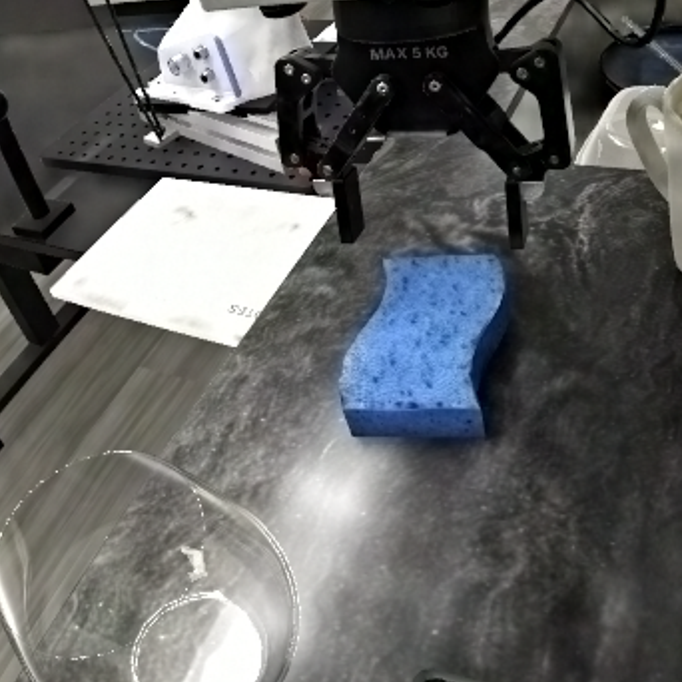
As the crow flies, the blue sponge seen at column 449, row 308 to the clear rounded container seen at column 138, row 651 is 249 mm.
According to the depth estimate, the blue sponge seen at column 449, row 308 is 415 mm from the camera.
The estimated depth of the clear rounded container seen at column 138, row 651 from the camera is 234 mm.
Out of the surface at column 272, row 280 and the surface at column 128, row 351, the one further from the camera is the surface at column 128, row 351.
